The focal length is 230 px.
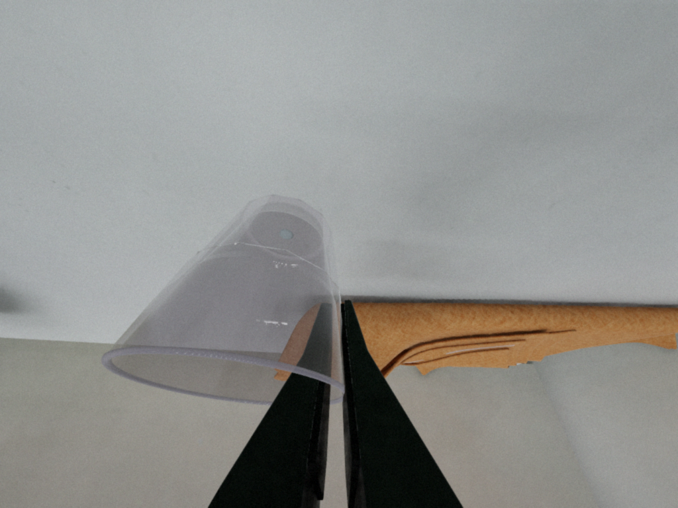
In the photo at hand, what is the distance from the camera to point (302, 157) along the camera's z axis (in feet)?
0.448

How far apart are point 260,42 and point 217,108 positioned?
39 millimetres

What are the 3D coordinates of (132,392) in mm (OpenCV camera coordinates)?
(-373, 250, 406)

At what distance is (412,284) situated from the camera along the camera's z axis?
0.244 metres

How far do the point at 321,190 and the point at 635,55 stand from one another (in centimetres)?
15.8

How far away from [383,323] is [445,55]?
221 millimetres

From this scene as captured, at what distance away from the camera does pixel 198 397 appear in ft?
1.360

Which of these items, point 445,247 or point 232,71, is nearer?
point 232,71

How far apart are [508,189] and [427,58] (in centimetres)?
10.0

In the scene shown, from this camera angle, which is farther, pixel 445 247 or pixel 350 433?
pixel 445 247

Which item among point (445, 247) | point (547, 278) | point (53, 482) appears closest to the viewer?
point (445, 247)

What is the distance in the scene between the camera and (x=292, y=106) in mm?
116

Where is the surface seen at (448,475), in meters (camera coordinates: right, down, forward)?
(0.191, 0.387, 0.393)

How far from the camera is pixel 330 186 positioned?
5.98 inches

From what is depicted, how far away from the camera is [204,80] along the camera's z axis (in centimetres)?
10.8

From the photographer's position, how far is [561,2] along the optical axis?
0.087 metres

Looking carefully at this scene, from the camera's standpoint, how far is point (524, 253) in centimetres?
20.0

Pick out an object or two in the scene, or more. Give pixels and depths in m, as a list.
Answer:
- orange folded cloth [496,342]: 0.280 m
- clear drinking cup [264,263]: 0.079 m
